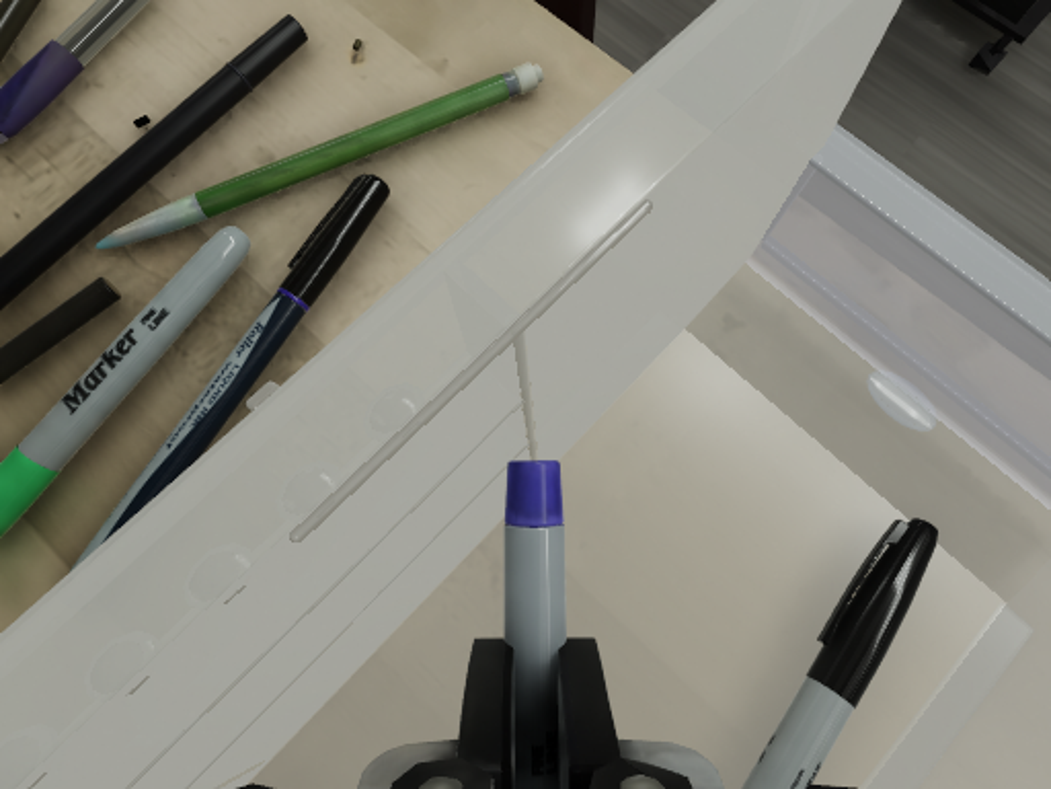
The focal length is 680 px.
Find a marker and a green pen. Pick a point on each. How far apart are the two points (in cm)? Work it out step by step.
Marker: pixel (132, 364), depth ~ 19.5 cm
Green pen: pixel (294, 163), depth ~ 21.3 cm
Gap in the image plane ~ 7.5 cm
Depth gap = 21.3 - 19.5 = 1.8 cm
Total distance = sqrt(gap in the image plane**2 + depth gap**2) = sqrt(7.5**2 + 1.8**2) = 7.7 cm
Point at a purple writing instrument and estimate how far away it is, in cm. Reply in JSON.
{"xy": [95, 25], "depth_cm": 22.6}
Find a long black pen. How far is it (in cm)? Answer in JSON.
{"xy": [21, 259], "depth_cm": 20.3}
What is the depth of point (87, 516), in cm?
19.4
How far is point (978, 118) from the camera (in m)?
1.293
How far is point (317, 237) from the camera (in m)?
0.204
